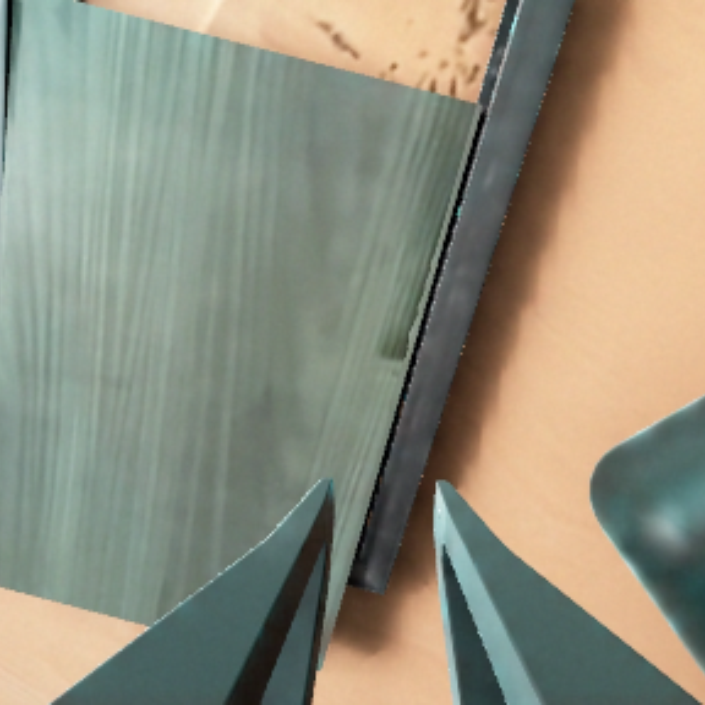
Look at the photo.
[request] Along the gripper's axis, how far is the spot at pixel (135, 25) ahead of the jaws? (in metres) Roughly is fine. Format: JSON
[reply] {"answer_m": 0.14}
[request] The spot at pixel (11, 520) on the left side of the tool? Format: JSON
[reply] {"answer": true}
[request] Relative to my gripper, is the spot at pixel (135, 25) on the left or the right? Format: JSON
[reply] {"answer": "left"}
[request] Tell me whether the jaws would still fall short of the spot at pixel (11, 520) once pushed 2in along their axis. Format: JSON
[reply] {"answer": true}
